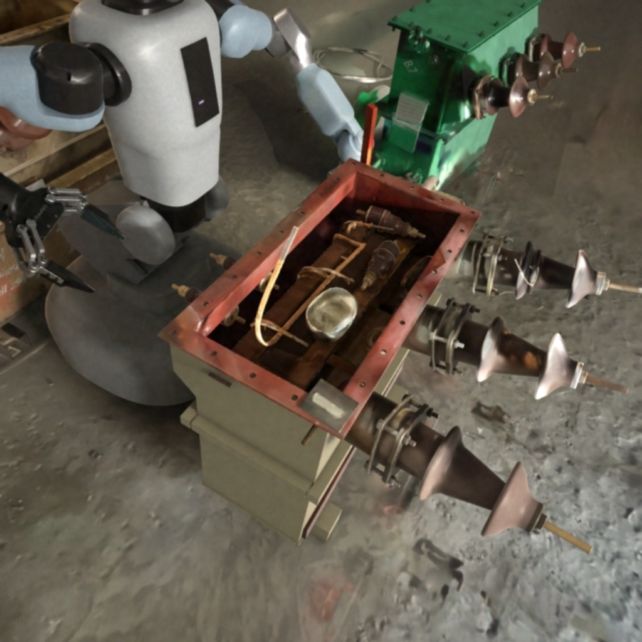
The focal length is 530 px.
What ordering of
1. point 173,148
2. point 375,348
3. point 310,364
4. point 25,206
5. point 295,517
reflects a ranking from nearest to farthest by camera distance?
point 25,206 < point 375,348 < point 310,364 < point 173,148 < point 295,517

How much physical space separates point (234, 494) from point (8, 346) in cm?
84.2

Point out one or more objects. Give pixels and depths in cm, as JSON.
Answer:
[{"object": "grey metal plate", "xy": [337, 403], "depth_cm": 81.9}, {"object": "small insulator", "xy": [385, 257], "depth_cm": 113.7}, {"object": "brown ceramic insulator", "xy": [394, 221], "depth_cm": 124.7}, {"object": "open topped transformer tank", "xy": [240, 348], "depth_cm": 98.0}, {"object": "white tub", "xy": [323, 313], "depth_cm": 105.9}]

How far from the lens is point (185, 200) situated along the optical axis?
45.56 inches

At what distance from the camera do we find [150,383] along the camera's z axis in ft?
4.53

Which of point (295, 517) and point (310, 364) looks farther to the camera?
point (295, 517)

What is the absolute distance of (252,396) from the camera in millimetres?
916

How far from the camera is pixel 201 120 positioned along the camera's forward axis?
41.08 inches

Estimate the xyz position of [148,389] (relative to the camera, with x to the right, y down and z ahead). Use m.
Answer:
(-0.456, 0.180, 1.399)

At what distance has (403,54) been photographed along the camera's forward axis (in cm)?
174.2

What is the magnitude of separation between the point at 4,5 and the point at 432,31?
4.079 feet

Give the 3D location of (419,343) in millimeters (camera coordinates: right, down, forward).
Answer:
(189, 43, 1016)

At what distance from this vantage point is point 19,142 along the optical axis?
3.903 ft

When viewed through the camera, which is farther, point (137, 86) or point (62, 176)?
point (62, 176)

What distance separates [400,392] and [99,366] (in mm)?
849

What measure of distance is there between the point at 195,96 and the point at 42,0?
33.93 inches

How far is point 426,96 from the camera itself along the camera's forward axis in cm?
178.1

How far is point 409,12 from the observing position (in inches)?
67.75
